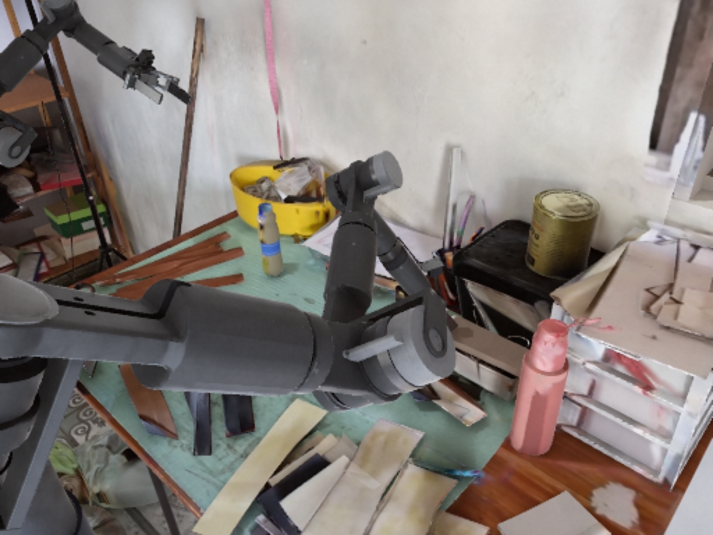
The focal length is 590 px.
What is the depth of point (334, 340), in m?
0.562
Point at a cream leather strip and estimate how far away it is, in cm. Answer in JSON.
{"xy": [295, 420], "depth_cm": 99.9}
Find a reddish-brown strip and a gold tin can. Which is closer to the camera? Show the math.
Reddish-brown strip: at (231, 251), depth ~ 145.6 cm
Gold tin can: at (567, 254), depth ~ 102.2 cm
Comparison: 102.2 < 145.6
Answer: gold tin can
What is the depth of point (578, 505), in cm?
85.0
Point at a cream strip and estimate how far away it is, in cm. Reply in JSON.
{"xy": [386, 459], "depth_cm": 91.7}
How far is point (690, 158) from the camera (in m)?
0.955
